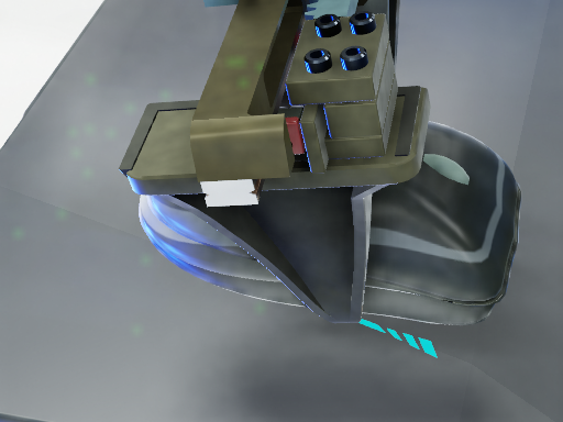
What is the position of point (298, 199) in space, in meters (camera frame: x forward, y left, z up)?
(0.304, -0.004, 0.003)

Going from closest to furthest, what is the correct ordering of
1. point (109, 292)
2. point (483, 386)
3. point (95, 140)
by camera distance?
point (483, 386)
point (109, 292)
point (95, 140)

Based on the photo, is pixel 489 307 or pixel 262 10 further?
pixel 489 307

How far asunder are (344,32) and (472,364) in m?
0.142

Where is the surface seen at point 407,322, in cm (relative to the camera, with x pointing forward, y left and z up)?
(39.0, -3.7, -3.2)

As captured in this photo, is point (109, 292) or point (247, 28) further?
point (109, 292)

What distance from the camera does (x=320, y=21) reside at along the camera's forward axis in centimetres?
26.6

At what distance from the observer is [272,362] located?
381 millimetres

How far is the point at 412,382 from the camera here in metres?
0.372

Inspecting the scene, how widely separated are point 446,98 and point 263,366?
14.4 centimetres

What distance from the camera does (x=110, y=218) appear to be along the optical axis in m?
0.433

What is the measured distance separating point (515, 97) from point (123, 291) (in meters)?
0.162

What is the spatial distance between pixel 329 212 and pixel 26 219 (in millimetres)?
160

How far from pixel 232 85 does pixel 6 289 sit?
18.8cm

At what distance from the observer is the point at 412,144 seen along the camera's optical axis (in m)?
0.262

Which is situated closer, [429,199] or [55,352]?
[429,199]

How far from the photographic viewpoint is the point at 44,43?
0.667m

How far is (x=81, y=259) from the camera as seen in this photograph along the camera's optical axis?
41.8 cm

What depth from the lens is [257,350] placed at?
1.262ft

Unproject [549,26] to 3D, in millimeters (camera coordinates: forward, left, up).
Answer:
(512, -102, 70)

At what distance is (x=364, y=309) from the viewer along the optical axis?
334 millimetres

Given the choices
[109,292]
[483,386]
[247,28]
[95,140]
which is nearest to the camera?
[247,28]

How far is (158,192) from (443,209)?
81mm
